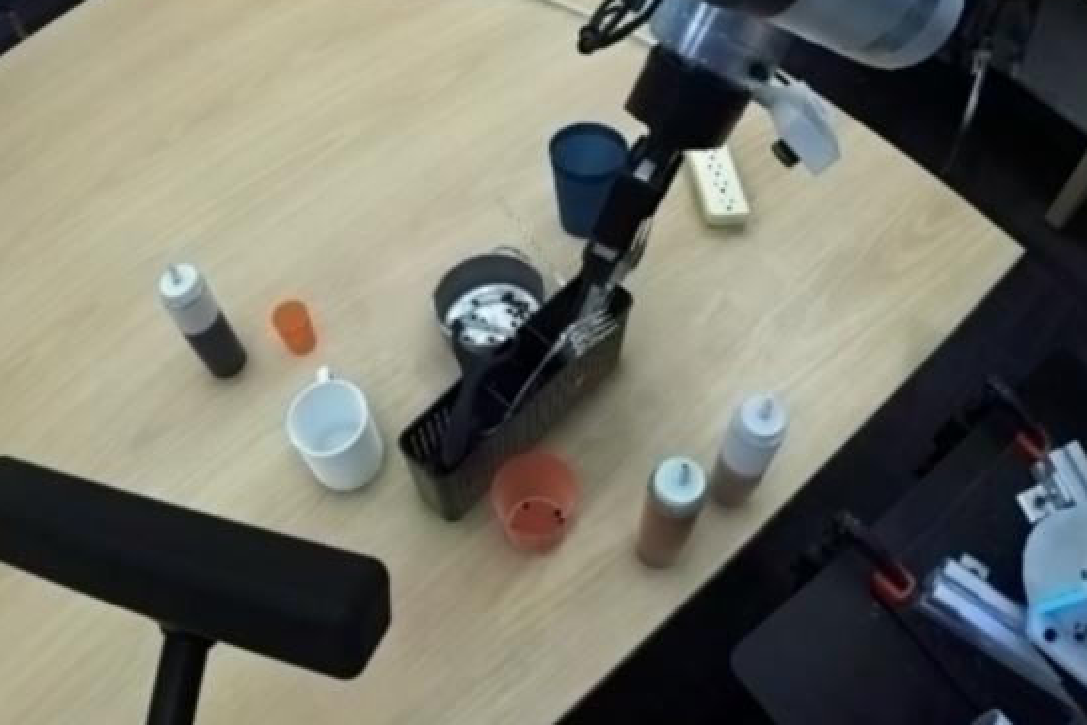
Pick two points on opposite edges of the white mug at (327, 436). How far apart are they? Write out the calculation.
Real size ≈ 7.5 cm
Endpoints: (300, 455), (368, 408)
Size in the image = √((368 - 300)² + (455 - 408)²) = 83 px
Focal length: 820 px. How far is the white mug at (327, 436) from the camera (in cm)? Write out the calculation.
Depth = focal length · real size / size in the image = 820 · 7.5 / 83 = 74.1 cm
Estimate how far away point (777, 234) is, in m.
0.94
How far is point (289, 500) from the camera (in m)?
0.78
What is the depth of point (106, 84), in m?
1.04
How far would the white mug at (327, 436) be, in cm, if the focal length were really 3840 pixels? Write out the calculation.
Depth = focal length · real size / size in the image = 3840 · 7.5 / 83 = 347.0 cm
